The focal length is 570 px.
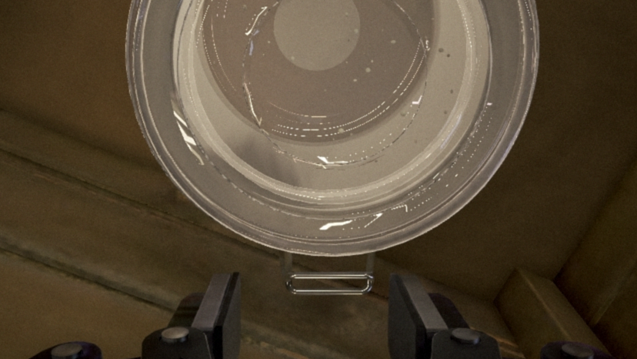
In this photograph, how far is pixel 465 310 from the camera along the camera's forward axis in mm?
252

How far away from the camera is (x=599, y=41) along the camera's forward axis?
9.05 inches

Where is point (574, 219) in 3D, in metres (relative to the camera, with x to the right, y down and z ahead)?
(0.113, 0.018, 0.258)

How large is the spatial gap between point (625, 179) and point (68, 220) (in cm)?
22.4

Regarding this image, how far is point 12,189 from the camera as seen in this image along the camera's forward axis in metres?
0.185

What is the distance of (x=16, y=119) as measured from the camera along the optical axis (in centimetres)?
22.7

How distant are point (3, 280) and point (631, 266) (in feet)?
0.724

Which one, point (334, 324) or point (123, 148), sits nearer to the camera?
point (334, 324)

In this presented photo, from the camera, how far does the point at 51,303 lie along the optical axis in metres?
0.146

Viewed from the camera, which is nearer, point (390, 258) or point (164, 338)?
point (164, 338)

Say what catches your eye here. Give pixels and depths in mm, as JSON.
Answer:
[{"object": "clear glass jar", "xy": [297, 42], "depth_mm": 124}]

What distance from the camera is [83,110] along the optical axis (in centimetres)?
23.1

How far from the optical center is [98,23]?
0.219 m

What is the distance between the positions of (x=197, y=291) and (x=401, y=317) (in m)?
0.073

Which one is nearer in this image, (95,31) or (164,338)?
(164,338)

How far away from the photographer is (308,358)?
0.569 feet

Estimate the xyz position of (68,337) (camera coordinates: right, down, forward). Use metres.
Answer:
(-0.061, 0.039, 0.139)
